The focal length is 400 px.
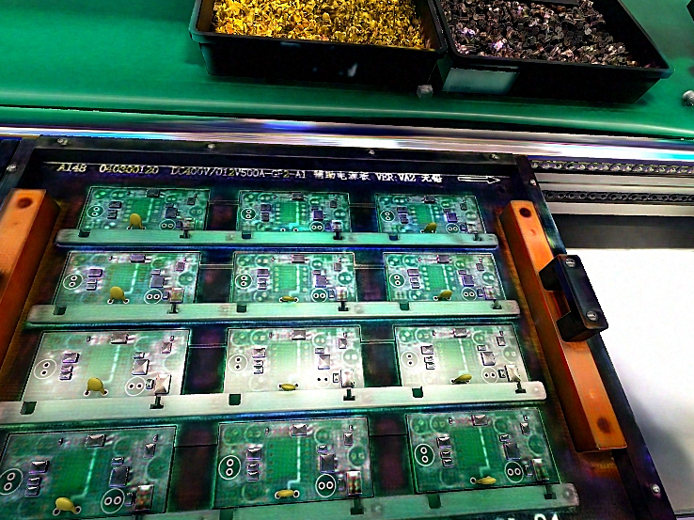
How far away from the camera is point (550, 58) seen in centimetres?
31.7

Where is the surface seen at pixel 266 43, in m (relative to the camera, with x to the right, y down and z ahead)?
(-0.054, -0.144, 0.264)

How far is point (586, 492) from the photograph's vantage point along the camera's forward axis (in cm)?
18.0

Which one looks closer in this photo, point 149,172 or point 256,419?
point 256,419

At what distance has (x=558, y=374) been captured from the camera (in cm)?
20.1

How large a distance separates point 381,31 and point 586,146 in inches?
7.00

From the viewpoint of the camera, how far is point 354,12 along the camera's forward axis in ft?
1.043

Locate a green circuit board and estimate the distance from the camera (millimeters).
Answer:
(334,442), 177 millimeters

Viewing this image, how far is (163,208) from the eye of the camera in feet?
0.757

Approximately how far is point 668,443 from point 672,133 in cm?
23.4

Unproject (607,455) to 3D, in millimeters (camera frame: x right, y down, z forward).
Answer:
(123, 93, 189)

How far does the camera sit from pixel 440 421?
188 mm

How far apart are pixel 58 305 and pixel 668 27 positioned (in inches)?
23.10

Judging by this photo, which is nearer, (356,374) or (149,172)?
(356,374)

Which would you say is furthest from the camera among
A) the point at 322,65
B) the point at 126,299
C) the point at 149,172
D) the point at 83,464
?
the point at 322,65

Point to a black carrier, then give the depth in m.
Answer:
[16,228], 0.196 m

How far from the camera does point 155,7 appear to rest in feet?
1.074

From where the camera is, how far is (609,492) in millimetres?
181

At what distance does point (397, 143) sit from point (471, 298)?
0.393 feet
